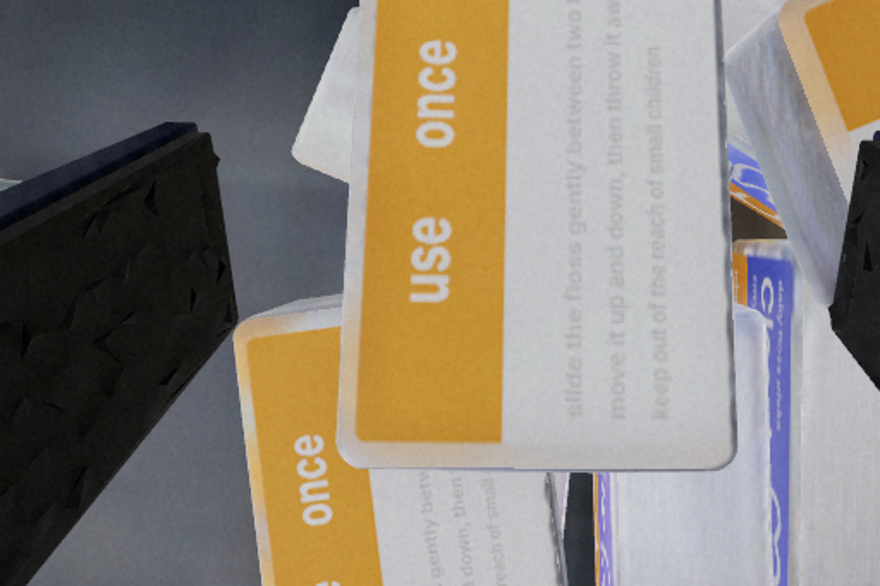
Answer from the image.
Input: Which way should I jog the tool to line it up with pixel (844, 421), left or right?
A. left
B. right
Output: B
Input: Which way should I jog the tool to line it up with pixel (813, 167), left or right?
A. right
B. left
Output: A
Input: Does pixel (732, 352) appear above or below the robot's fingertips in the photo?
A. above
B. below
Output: B
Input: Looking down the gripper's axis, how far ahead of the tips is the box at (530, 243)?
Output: 14mm
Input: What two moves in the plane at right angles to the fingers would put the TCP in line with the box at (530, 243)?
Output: 1mm to the left; 7mm down
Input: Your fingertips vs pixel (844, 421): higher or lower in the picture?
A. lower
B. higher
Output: B
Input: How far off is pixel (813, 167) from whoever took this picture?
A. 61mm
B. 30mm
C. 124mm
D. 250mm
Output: C
